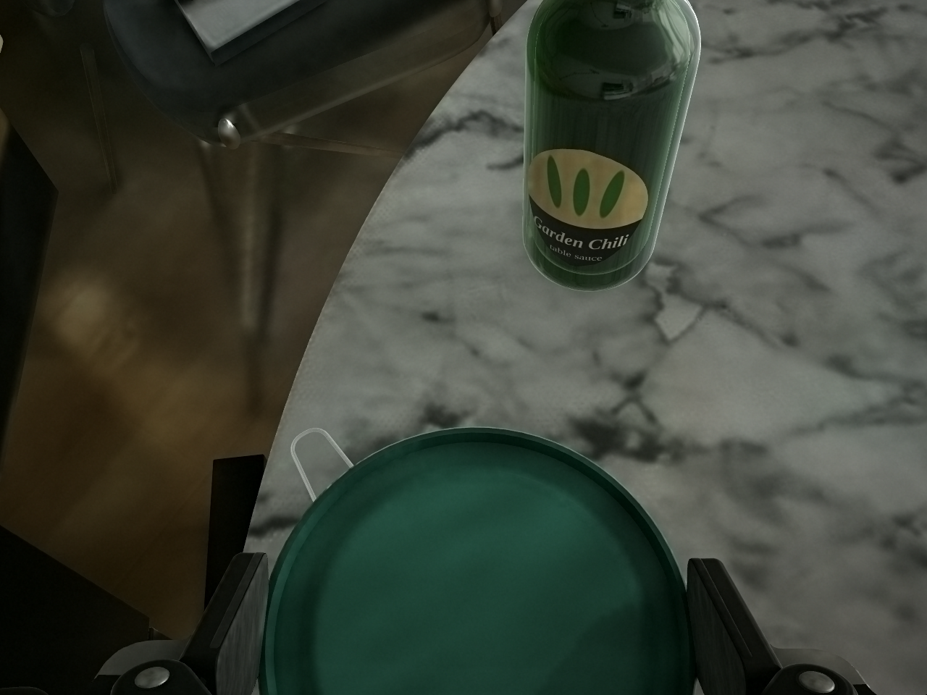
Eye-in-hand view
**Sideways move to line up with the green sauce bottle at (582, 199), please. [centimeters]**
right by 3.3 cm

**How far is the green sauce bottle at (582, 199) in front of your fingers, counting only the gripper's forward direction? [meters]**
0.086 m

